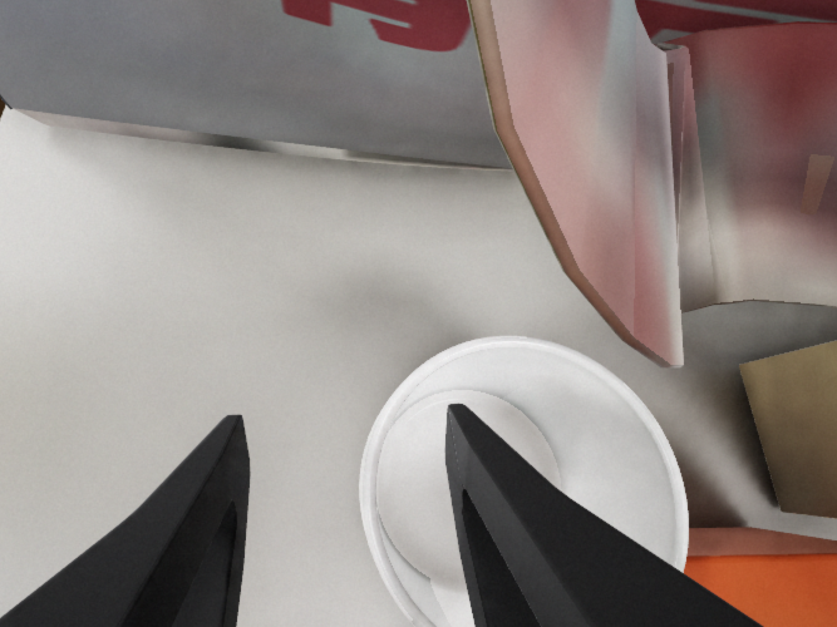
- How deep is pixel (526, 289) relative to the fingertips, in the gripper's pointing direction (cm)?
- I'd say 7.3 centimeters.
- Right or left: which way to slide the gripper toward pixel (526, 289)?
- Right.
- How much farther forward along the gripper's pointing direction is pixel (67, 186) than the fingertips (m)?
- Something like 0.105 meters.
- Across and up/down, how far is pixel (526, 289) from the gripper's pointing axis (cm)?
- Shift 5.9 centimeters right and 1.2 centimeters down.
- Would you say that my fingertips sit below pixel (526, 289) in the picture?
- Yes.
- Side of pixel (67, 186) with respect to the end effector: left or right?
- Confirmed: left.
